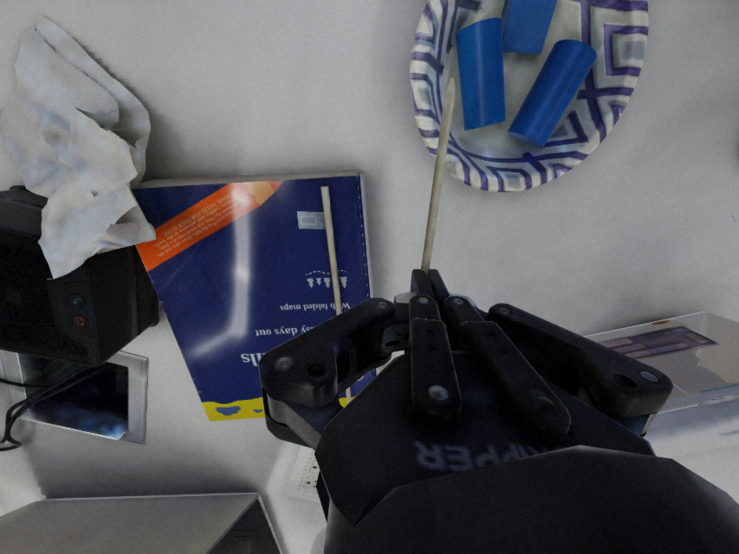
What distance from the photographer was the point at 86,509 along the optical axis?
429 millimetres

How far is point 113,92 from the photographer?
0.753ft

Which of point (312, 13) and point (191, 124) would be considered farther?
point (191, 124)

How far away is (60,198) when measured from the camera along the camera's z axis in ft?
0.686

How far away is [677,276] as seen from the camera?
27.7cm

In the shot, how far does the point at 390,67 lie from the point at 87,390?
567 mm

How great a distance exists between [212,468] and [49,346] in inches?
11.27

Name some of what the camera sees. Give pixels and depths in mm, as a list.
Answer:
- crumpled white tissue [92, 139]: 205 mm
- wooden skewer [432, 218]: 150 mm
- blue cylinder [487, 89]: 194 mm

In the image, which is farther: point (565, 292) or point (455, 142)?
point (565, 292)

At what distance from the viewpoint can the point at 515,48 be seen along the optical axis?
0.196 meters

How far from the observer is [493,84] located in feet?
0.633

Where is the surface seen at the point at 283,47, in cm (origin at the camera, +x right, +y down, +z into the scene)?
(-6.2, -16.9, 21.8)

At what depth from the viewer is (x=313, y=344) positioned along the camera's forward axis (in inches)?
3.74

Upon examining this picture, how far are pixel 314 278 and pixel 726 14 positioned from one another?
1.166ft

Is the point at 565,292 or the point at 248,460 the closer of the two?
the point at 565,292

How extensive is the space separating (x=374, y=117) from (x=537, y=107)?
11.9cm

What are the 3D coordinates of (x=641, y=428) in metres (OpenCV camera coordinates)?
(0.078, 0.043, 0.079)

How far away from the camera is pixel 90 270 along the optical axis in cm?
22.5
